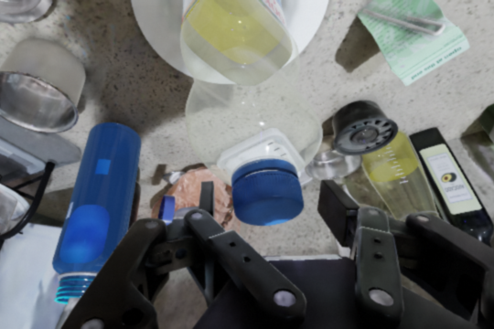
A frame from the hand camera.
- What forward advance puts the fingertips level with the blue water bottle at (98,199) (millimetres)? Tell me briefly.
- Something like 220 millimeters.
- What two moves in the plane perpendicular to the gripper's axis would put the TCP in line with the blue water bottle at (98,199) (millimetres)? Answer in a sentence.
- It's 198 millimeters left and 114 millimeters down.
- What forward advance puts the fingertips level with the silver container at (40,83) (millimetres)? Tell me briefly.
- Something like 297 millimeters.
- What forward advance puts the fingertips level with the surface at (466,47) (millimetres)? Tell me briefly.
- Something like 134 millimeters.
